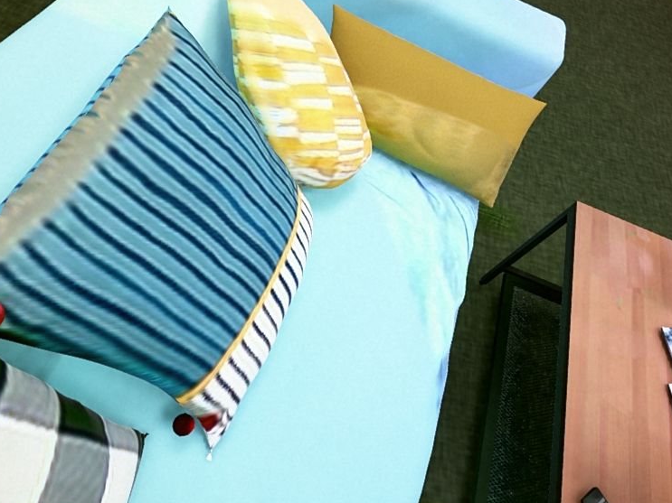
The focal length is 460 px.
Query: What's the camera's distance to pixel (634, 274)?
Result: Around 40.9 inches.
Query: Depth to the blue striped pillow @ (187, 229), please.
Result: Depth: 21.9 inches.
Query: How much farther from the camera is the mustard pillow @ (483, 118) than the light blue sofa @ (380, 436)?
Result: 7.0 inches, approximately.
